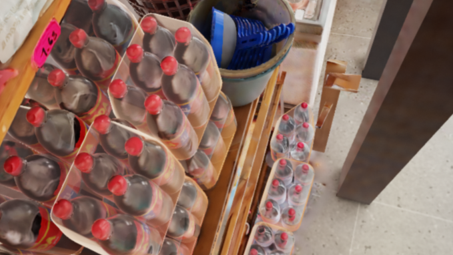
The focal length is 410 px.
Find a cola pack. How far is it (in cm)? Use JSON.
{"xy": [132, 165], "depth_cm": 63.8}
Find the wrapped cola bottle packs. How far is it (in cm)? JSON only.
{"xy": [179, 58], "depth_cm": 69.6}
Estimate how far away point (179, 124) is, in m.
0.723
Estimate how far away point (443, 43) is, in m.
0.681
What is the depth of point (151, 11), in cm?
100.6
